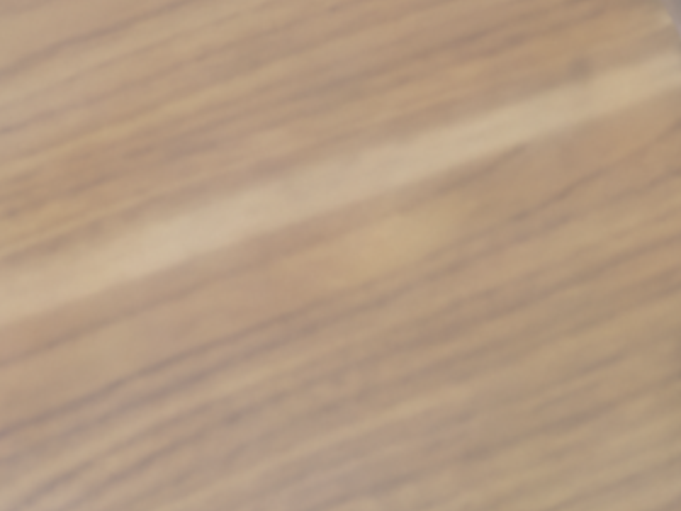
<question>Depth of the spot at (186,298) from the viewer? Roughly is fine. Reply in plain English.</question>
<answer>About 13 in from the camera.</answer>
<question>From the camera, how far is the spot at (176,368)? Roughly is fine. Reply in plain English.</question>
<answer>Depth: 13 in.</answer>
<question>Give the depth of the spot at (25,186) relative to the camera. Roughly is fine. Reply in plain English.</question>
<answer>14 in.</answer>
<question>Now find how far the spot at (59,137) is from the spot at (667,52). Roughly is fine. Reply in plain English.</question>
<answer>6 in or so.</answer>
<question>Camera-to-spot at (59,137) range? Roughly is fine. Reply in plain English.</question>
<answer>Close to 14 in.</answer>
<question>What's the 3D distance the spot at (25,186) to the spot at (186,298)? Roughly is fine. Reply in plain English.</question>
<answer>Approximately 2 in.</answer>
